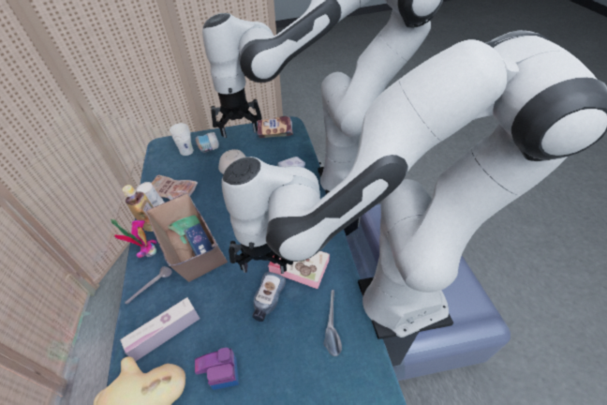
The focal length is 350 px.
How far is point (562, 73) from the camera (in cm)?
41.3
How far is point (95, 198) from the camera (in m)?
1.776
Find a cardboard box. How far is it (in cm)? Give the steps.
Pixel: (169, 215)
Edges: (166, 201), (203, 274)
Apparent span = sqrt((203 - 166)^2 + (274 - 201)^2) = 82 px
Actual span: about 27.6 cm
Distance = focal length * actual span / apparent span = 350 * 27.6 / 82 = 117.8 cm
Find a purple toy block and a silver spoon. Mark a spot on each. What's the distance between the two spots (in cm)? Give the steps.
Purple toy block: at (216, 382), depth: about 82.3 cm
Silver spoon: at (333, 340), depth: about 90.6 cm
Difference in the image plane: about 30.0 cm
Depth difference = 90.6 - 82.3 = 8.3 cm
Distance = sqrt(difference in the image plane^2 + depth difference^2) = sqrt(30.0^2 + 8.3^2) = 31.1 cm
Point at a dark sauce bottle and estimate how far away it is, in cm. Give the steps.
Pixel: (276, 284)
Edges: (261, 310), (276, 273)
Apparent span = sqrt((276 - 261)^2 + (310 - 273)^2) = 40 px
Actual span: about 11.6 cm
Distance = focal length * actual span / apparent span = 350 * 11.6 / 40 = 101.5 cm
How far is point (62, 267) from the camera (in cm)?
168.7
